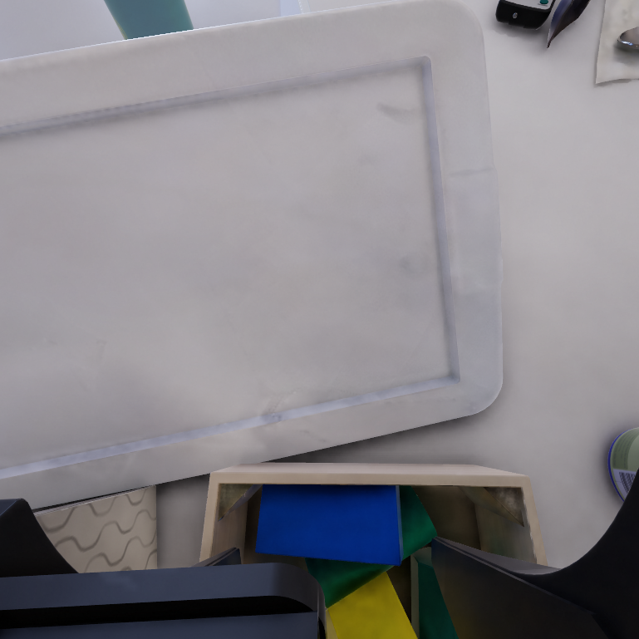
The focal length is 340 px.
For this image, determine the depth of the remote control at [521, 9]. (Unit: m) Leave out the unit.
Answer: 0.299
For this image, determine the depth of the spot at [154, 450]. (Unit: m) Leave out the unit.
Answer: 0.189
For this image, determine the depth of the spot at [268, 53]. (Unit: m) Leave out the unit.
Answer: 0.131
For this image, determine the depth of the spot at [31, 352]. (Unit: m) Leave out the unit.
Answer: 0.171
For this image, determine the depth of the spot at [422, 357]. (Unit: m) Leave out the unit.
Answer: 0.190
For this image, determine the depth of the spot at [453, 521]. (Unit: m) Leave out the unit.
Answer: 0.191
